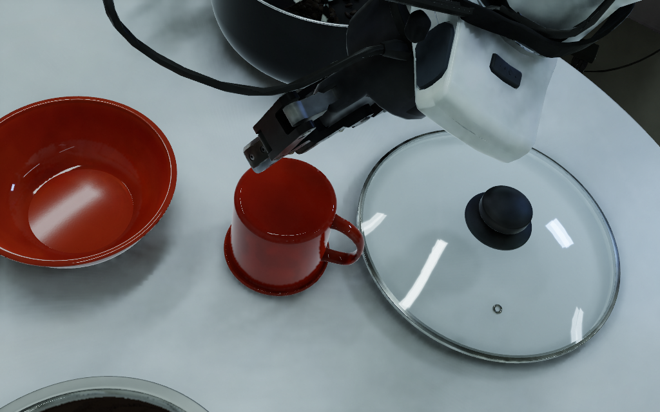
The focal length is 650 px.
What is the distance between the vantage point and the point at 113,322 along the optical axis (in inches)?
19.92

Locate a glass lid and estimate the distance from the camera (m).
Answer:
(436, 254), 0.553 m

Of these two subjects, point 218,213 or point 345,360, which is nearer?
point 345,360

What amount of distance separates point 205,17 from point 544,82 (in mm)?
481

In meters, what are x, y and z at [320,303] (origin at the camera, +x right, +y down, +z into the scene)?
(-0.008, 0.082, 0.542)

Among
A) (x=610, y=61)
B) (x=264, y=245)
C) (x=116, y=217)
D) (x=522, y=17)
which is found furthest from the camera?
(x=610, y=61)

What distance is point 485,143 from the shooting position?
305mm

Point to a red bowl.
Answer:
(123, 161)

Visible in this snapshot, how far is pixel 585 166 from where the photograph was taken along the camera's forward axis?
0.67 metres

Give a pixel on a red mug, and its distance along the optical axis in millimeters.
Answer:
[276, 235], 476 millimeters

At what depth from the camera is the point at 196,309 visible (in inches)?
20.55

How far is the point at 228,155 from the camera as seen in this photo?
24.08 inches

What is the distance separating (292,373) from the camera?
505 mm

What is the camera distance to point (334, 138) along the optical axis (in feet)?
2.11

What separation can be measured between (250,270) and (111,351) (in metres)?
0.12

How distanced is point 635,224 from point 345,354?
1.082ft

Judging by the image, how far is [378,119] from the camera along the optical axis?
66.5cm

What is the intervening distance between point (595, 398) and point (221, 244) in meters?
0.34

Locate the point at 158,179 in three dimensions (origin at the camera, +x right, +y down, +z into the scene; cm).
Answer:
(-14.7, -2.3, 55.4)

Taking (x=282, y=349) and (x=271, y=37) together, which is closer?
(x=282, y=349)
